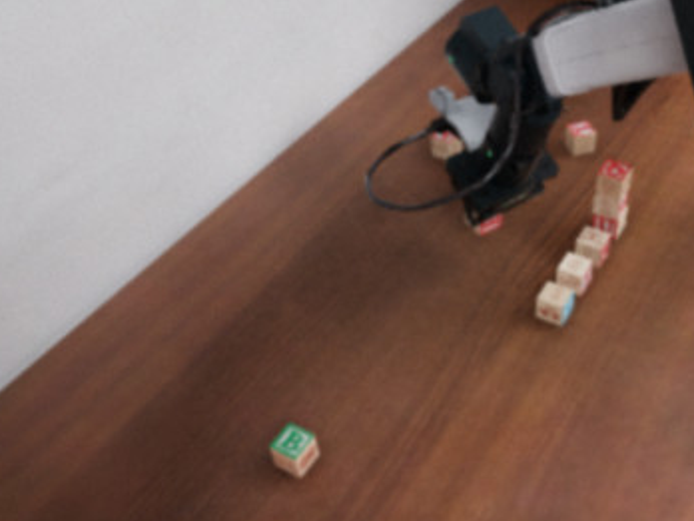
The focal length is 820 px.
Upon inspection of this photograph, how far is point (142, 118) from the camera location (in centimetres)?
90.8

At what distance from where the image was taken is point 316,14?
1089 millimetres

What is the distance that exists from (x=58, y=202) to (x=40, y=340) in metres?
0.150

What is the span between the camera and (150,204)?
96.1 centimetres

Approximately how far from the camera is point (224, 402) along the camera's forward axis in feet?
2.715

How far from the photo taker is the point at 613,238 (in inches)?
36.33

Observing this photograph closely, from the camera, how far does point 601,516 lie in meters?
0.683

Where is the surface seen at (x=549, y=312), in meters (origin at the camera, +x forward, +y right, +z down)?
(0.835, 0.212, 0.054)

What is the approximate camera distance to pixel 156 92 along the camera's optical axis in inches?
35.90

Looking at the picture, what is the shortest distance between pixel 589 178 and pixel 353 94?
384 mm

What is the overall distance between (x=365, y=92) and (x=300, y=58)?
15.2 centimetres

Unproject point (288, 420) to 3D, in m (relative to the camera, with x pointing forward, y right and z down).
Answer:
(0.801, -0.054, 0.153)

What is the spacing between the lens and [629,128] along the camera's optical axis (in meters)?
1.077

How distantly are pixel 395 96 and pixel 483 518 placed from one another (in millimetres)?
681

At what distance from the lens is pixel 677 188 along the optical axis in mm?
976

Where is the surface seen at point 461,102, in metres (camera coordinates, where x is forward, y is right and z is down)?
(0.851, 0.122, -0.165)

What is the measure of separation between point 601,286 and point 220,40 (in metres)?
0.514
